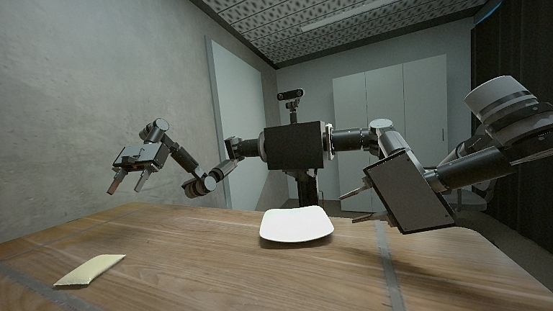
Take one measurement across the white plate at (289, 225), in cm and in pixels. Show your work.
Real size ≈ 21.4 cm
Opposite edges: (260, 227), (331, 222)
Size in the image = sqrt((331 - 260)^2 + (227 - 222)^2) = 71 px
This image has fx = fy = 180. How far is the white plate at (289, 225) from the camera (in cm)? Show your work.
Depth = focal length * real size / size in the image = 180 * 21.4 / 71 = 54.3 cm
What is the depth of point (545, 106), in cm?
22.5
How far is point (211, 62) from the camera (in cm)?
169.6
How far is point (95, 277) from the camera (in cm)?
41.7
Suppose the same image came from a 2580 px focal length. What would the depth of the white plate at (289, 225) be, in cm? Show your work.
Depth = focal length * real size / size in the image = 2580 * 21.4 / 71 = 777.6 cm
